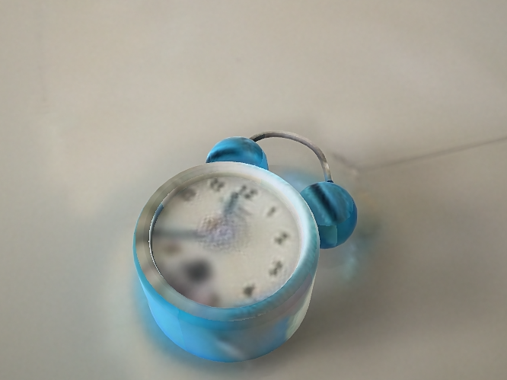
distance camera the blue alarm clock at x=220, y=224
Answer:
0.339 m
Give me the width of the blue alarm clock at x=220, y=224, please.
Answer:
0.127 m
